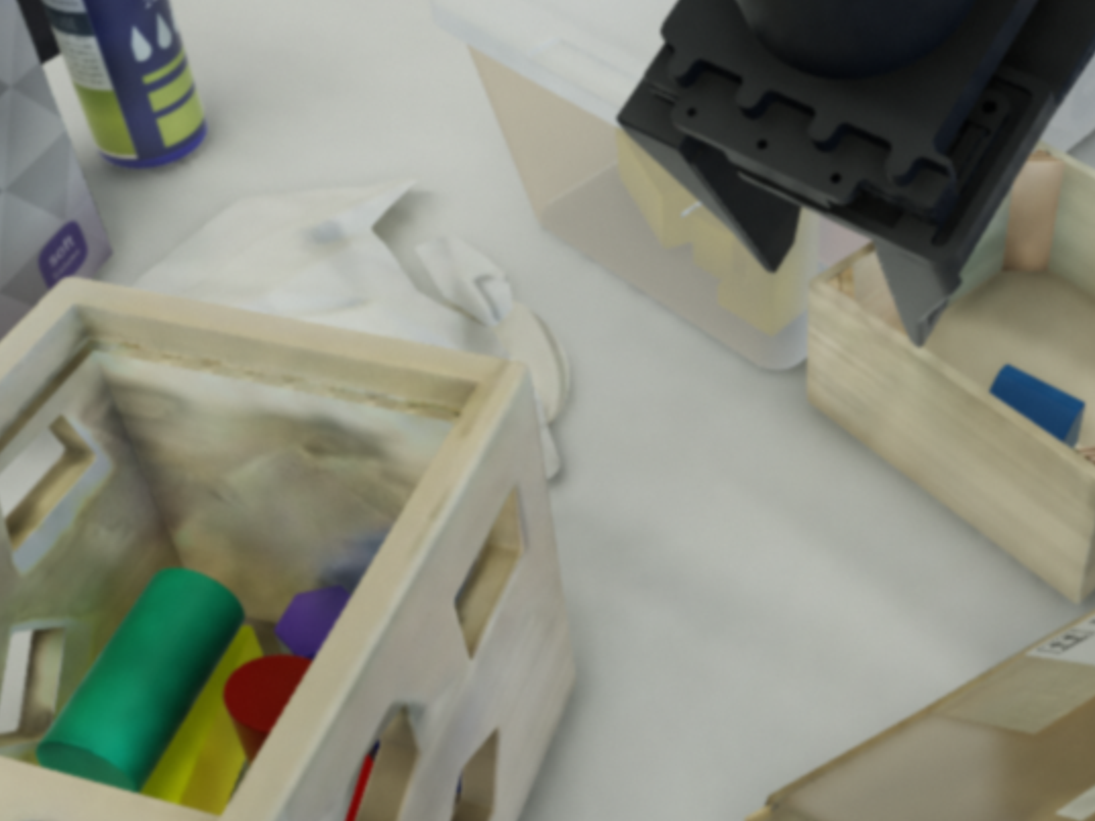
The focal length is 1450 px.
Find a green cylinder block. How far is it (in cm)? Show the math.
Pixel: (121, 703)
Endpoints: (100, 655), (189, 711)
Size in pixels = sqrt((189 - 100)^2 + (711 - 655)^2) = 105 px
Real size ≈ 2.9 cm
Depth = focal length * real size / size in pixels = 1450 * 2.9 / 105 = 40.0 cm
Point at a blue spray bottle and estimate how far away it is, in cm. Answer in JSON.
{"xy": [139, 66], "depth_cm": 64.4}
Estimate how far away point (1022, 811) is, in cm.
31.4
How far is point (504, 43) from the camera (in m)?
0.541
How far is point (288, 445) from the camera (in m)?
0.409
